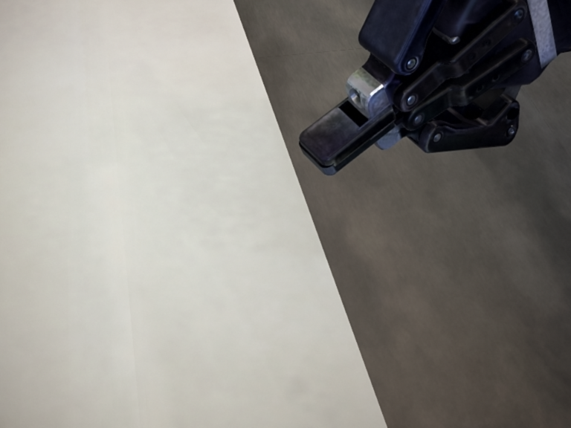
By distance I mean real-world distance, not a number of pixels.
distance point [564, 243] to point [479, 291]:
0.16 m.
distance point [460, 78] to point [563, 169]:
1.30 m.
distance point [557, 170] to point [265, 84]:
0.47 m.
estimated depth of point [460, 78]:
0.52 m.
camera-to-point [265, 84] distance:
1.92 m.
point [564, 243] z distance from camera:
1.65 m.
